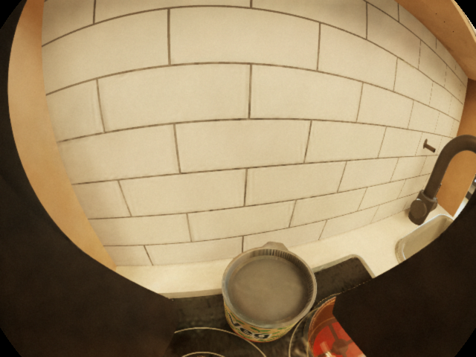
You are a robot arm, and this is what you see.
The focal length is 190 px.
how far is the tap spout in front of gripper along the direction its pointing
Reply in plain English.
=> Approx. 8.8 centimetres.
The spot at pixel x=137, y=131 sits on which side of the fingers, left or right? Reply in plain English.
=> Left for the spot at pixel x=137, y=131.
Please check if the fingers are aligned to the spot at pixel x=257, y=268 within 1.9 centimetres. Reply YES or NO.
=> YES
Should the hand be moved left or right to match up with the tap spout? Reply in plain English.
=> It's right for the tap spout.
to reach the spot at pixel x=297, y=18 do the jaws go right? Reply YES or NO.
=> YES
